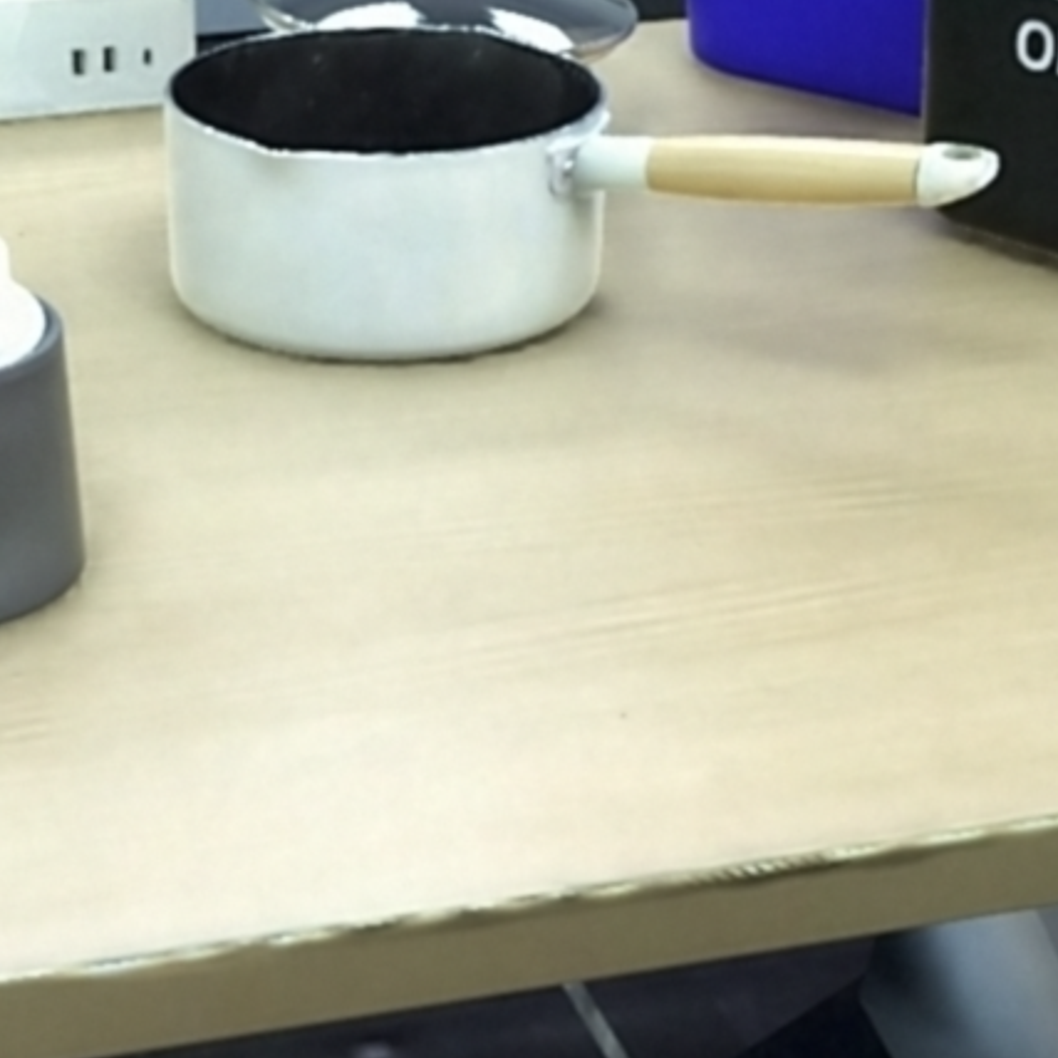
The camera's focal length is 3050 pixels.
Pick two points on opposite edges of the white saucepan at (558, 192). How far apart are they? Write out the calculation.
Physical size ≈ 28.6 cm
Edge pixels: (166, 192), (973, 192)
Size in the image = 973 − 166 = 807 px
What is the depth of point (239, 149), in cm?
107.4
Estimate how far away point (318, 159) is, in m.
1.06
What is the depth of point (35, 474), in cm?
89.6
